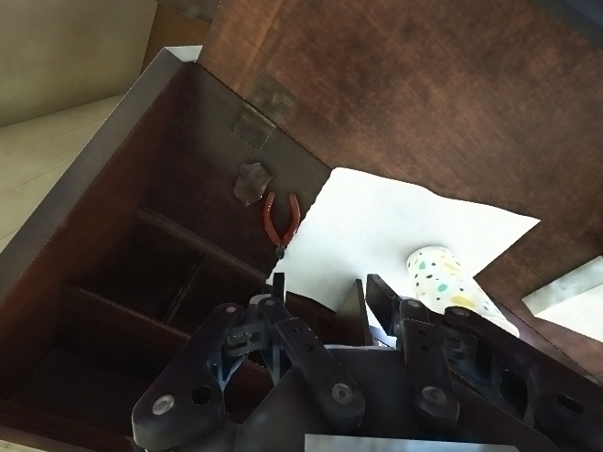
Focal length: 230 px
Q: For alignment with the side cutters seen at (291,232), what lateral step should the arm take?
A: Should be 0.017 metres left.
Q: how far to the small dark scrap seen at (252,177) from gripper tips in each direction
A: Head 0.068 metres left, 0.072 metres up and 0.143 metres forward.
Q: Tell me the along-axis distance from the gripper's tips to the side cutters seen at (291,232).
A: About 0.168 metres along the axis.
Q: Say whether the arm needs to shift left or right to align with the surface at (298,28).
A: Left, as far as I can tell.
Q: How far in the gripper's pointing direction does the surface at (65,307) lie beyond the fingertips?
A: 0.112 metres.
Q: What move in the plane normal to the approach direction makes the tool tip face the surface at (328,82) head-on?
A: Translate 0.016 metres right and 0.164 metres up.
Q: Say whether the surface at (65,307) is left of the gripper. Reply YES or NO.
A: YES
